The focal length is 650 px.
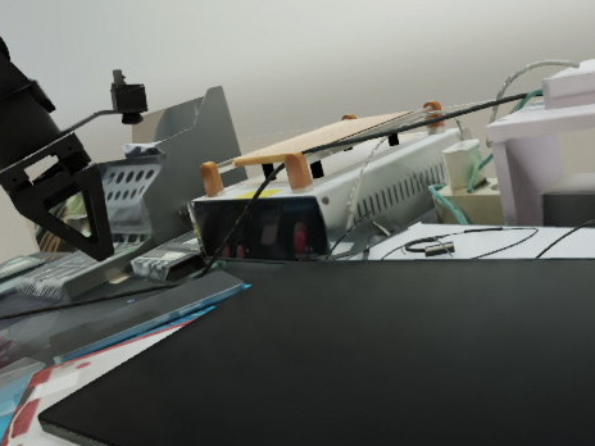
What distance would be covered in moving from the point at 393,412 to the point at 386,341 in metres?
0.07

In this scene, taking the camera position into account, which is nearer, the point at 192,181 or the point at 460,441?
the point at 460,441

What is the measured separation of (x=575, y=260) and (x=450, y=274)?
0.252 feet

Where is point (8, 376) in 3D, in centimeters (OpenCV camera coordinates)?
(-23.2, 12.4, 54.2)

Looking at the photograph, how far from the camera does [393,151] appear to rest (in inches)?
27.50

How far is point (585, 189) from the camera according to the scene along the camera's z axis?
0.54 meters

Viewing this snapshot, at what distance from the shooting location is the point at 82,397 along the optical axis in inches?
15.87

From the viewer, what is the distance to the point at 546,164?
57.2cm

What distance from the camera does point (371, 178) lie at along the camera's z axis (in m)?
0.61

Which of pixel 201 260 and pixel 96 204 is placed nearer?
pixel 96 204

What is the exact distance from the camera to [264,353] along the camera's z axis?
0.38 m

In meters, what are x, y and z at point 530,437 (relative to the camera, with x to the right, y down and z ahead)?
(0.086, 0.080, 0.232)

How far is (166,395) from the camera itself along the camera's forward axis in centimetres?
36.9

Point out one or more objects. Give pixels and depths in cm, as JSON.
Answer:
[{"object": "white desk shelf", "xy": [514, 154], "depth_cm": 52.7}, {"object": "black laptop screen", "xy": [503, 408], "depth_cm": 25.5}]

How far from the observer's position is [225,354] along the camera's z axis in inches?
15.73

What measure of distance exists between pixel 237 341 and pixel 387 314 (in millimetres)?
99

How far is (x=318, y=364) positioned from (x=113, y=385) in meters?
0.14
